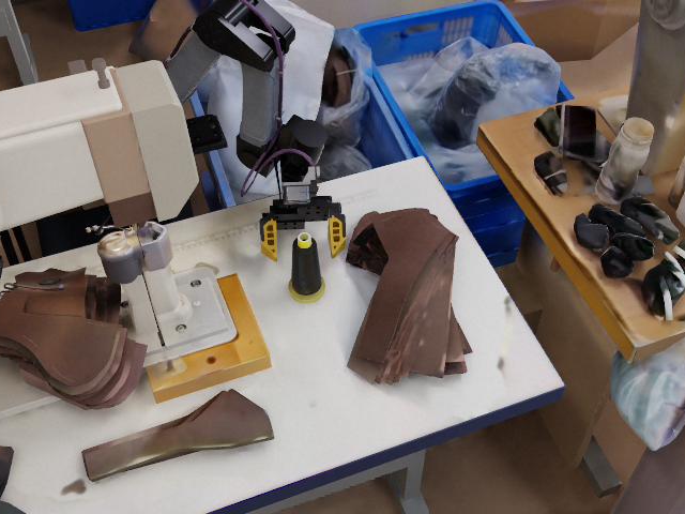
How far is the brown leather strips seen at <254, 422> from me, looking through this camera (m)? 1.27 m
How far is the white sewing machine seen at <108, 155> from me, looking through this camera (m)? 1.09 m
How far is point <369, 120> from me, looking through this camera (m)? 2.07 m
